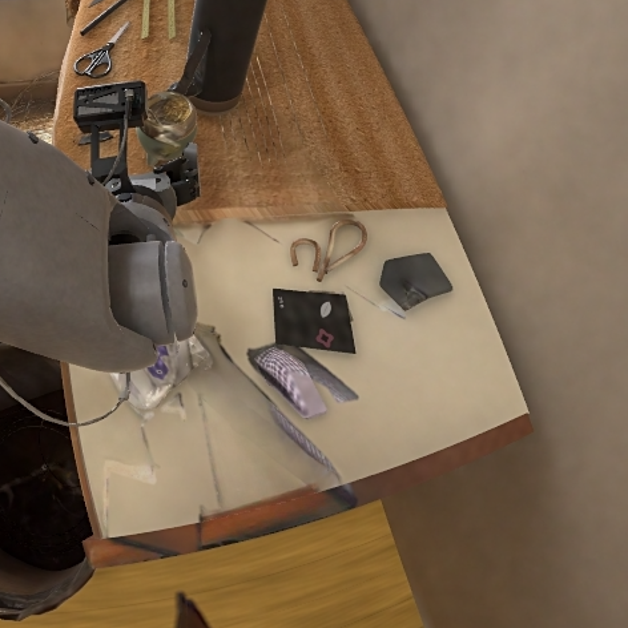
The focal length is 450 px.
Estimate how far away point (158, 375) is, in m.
0.451
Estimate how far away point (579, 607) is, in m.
0.536
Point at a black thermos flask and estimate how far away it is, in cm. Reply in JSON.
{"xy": [233, 17], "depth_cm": 49.8}
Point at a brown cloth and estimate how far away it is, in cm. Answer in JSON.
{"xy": [337, 176], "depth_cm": 67.7}
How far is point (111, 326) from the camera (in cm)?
22.4
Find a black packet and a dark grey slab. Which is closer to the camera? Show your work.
Black packet: at (301, 312), depth ≈ 55.4 cm
Dark grey slab: at (418, 278), depth ≈ 63.6 cm
Compare the depths: 55.4 < 63.6
Answer: black packet
